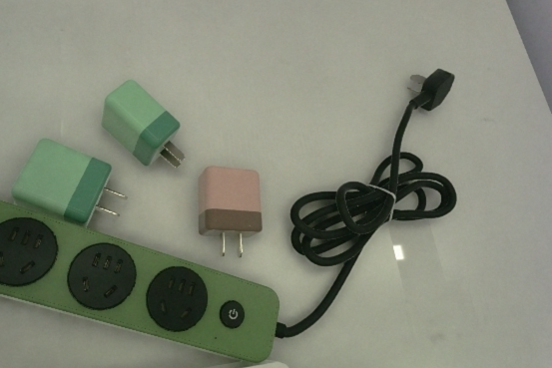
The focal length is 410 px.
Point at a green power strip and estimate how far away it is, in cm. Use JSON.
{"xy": [205, 317], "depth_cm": 24.2}
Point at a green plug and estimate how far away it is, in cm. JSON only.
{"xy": [144, 140], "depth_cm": 25.8}
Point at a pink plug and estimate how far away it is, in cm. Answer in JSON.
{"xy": [223, 203], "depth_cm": 27.3}
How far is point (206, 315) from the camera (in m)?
0.242
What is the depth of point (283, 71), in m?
0.370
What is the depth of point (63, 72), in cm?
29.2
